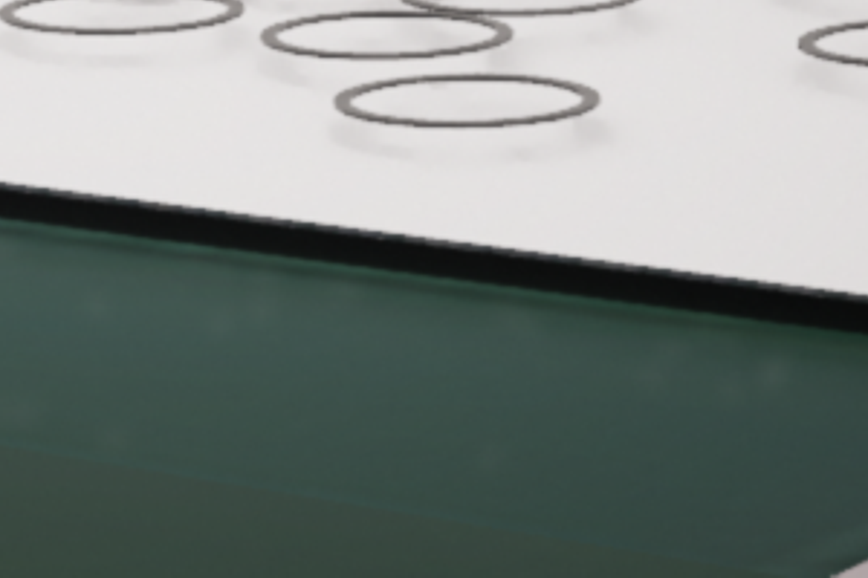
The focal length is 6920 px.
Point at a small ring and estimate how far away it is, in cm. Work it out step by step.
Position in the image: (493, 24)
Edge pixels: (261, 36), (511, 36)
Size in pixels = 511 - 261 = 250 px
Physical size: about 1.8 cm
Depth = focal length * physical size / size in pixels = 6920 * 1.8 / 250 = 49.8 cm
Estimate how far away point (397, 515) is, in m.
0.370
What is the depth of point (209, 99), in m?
0.476
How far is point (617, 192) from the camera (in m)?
0.441
